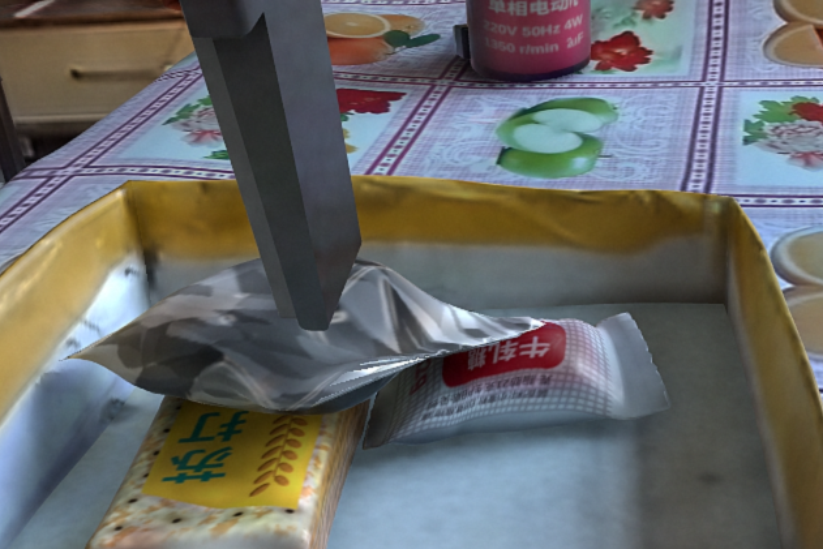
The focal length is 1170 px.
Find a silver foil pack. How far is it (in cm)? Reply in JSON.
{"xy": [281, 360], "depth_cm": 26.4}
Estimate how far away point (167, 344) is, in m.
0.28
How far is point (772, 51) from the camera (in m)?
0.56
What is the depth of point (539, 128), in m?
0.50
